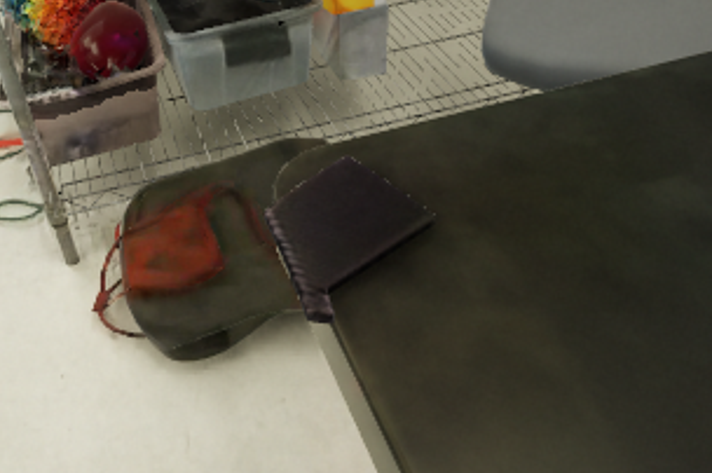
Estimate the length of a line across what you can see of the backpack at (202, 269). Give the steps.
Physical span ≈ 31.8 cm
Edge pixels: (188, 362), (220, 159)
Apparent span = √((220 − 188)² + (362 − 159)²) = 206 px
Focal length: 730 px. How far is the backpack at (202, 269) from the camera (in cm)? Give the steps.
Depth = focal length × physical span / apparent span = 730 × 31.8 / 206 = 112.7 cm
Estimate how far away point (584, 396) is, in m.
0.115
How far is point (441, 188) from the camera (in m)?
0.156
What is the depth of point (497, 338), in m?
0.125
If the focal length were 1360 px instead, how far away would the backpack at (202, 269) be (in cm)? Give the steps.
Depth = focal length × physical span / apparent span = 1360 × 31.8 / 206 = 209.9 cm
